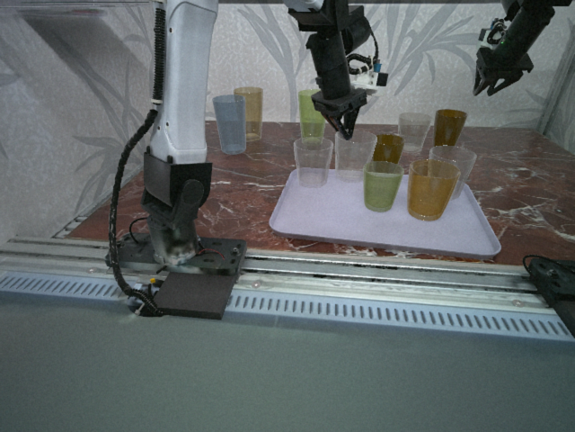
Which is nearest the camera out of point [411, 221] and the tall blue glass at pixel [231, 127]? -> point [411, 221]
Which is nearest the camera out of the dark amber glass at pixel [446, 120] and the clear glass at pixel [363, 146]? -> the clear glass
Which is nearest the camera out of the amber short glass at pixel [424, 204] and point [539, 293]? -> point [539, 293]
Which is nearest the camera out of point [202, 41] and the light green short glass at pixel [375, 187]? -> point [202, 41]
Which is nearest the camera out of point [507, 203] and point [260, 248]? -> point [260, 248]
